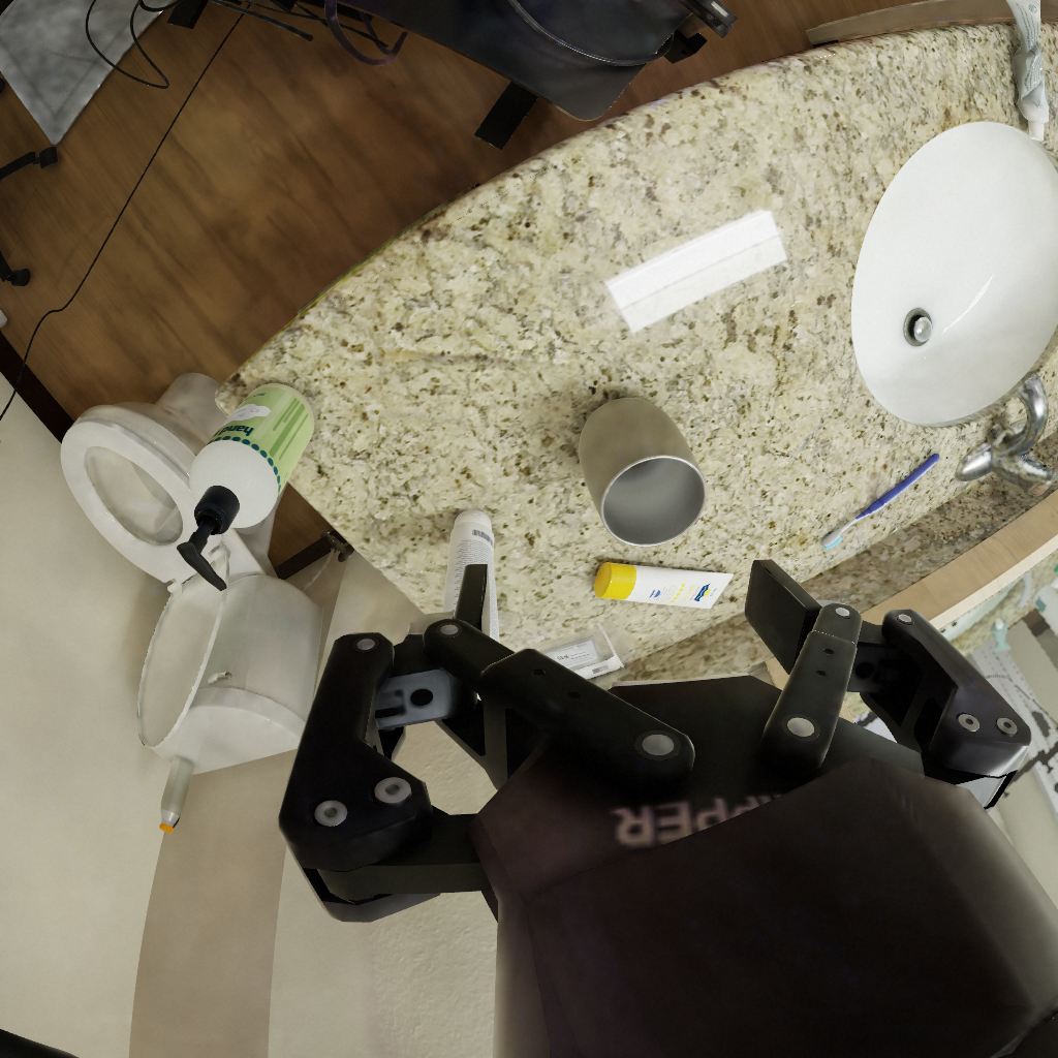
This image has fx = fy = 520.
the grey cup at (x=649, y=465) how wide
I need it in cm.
7.9 cm

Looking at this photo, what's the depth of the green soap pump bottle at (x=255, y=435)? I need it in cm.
31.7 cm

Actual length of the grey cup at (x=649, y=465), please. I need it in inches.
4.6 in

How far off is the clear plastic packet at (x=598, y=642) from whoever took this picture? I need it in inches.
24.3 in

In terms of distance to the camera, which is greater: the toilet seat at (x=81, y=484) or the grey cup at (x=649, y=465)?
the toilet seat

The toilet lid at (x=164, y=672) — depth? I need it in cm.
87.9 cm

